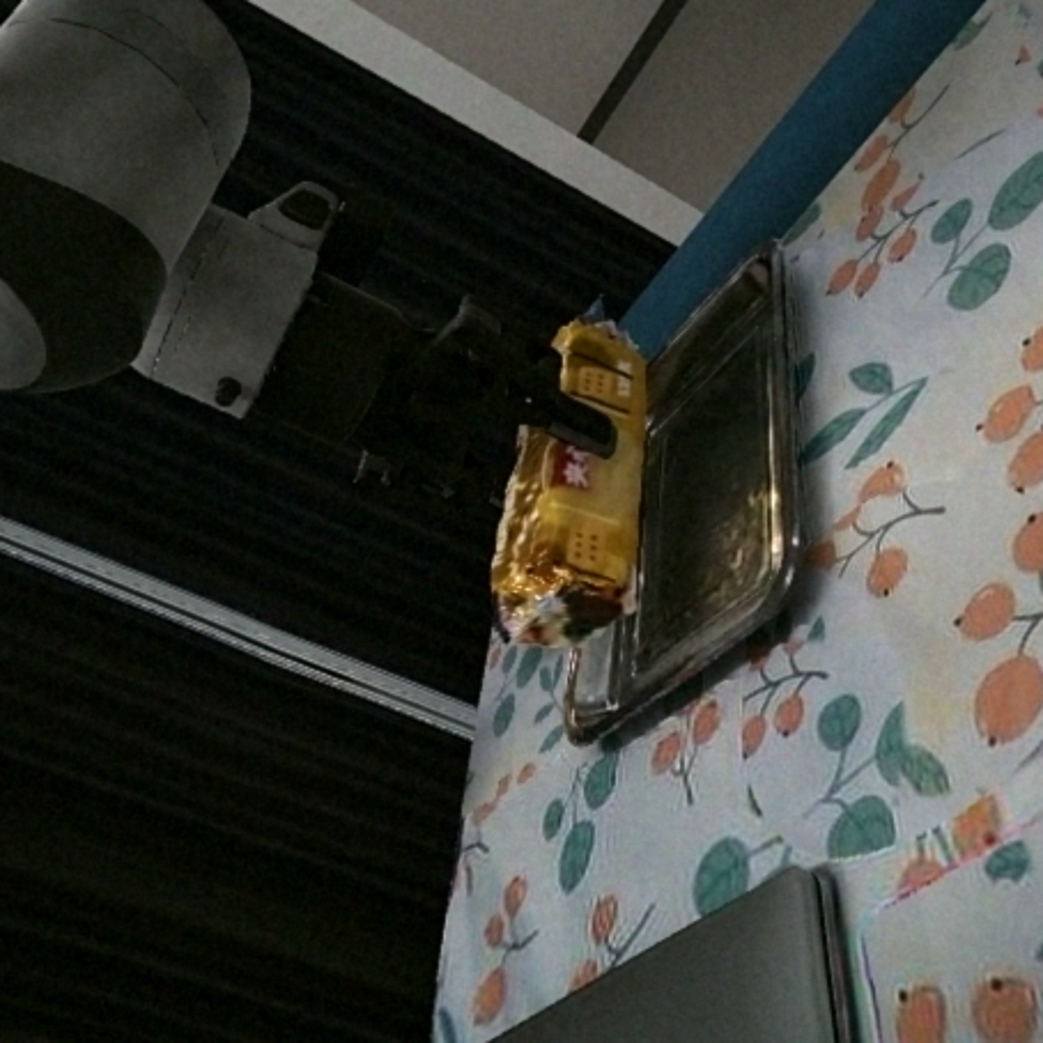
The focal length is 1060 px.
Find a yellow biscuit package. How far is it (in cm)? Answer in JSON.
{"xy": [589, 527], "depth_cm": 49.8}
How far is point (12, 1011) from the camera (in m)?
0.621
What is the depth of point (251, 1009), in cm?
69.7
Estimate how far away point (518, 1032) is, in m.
0.476
